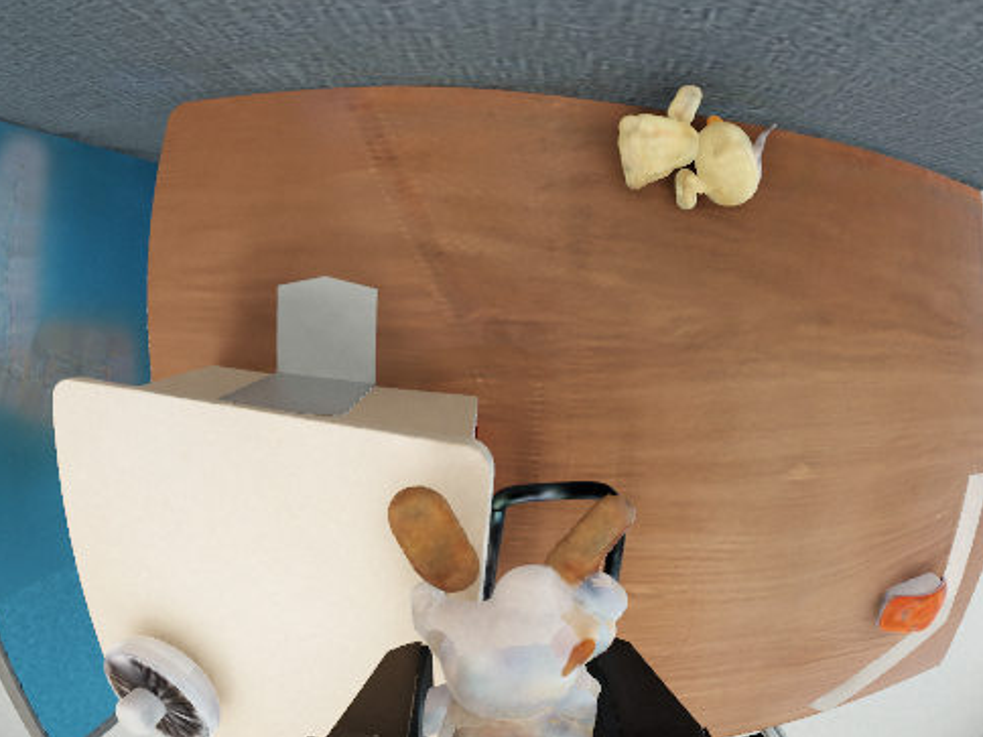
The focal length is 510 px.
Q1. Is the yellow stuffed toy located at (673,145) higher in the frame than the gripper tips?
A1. yes

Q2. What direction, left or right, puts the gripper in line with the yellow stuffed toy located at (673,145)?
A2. right

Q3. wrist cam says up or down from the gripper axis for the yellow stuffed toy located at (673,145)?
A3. up

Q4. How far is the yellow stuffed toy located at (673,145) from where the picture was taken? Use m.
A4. 0.195

